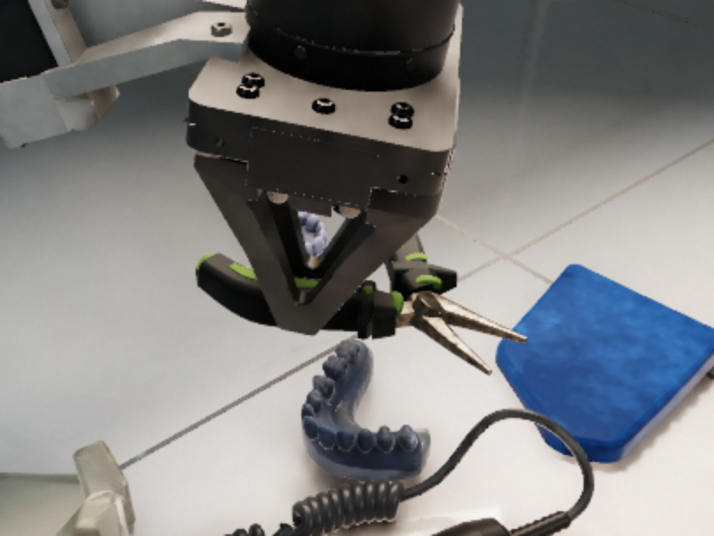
How far does the blue slab at (x=637, y=372) lie from the point of view of this shot? (Unit: inches) Answer in JSON. -> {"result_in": 15.6}
The point at (x=111, y=379) is how far from the camera? (Unit: inches) Answer in JSON. -> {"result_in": 15.6}
Which one is less deep in the scene, the blue-grey dental model at (x=348, y=459) or the point at (x=134, y=154)? Answer in JSON. -> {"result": "blue-grey dental model at (x=348, y=459)"}
Report the point-to-point distance between the blue-grey dental model at (x=348, y=459) and the blue slab at (x=637, y=372). (Unit: inches) Answer in JSON. -> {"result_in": 5.3}
how far is the point at (x=97, y=94) from the point at (x=111, y=379) in real life
(Unit: inches) Answer in JSON. -> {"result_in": 6.6}
